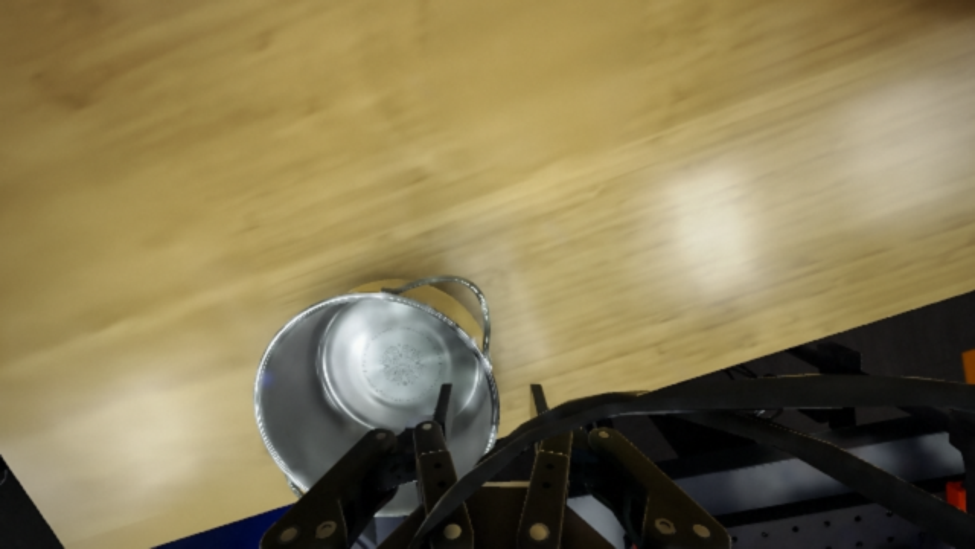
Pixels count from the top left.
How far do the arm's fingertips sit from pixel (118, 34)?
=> About 28.6 centimeters.
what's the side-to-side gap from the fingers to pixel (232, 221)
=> Left 15.5 centimeters.
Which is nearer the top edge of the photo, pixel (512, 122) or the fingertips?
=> Pixel (512, 122).
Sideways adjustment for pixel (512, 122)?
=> Right 1.2 centimeters.
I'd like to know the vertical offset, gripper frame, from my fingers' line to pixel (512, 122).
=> Up 15.3 centimeters.
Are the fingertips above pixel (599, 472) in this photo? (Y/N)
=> Y.
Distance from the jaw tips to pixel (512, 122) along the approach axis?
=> About 3.0 centimeters.
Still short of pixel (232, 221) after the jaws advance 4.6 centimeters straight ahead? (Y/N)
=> N.
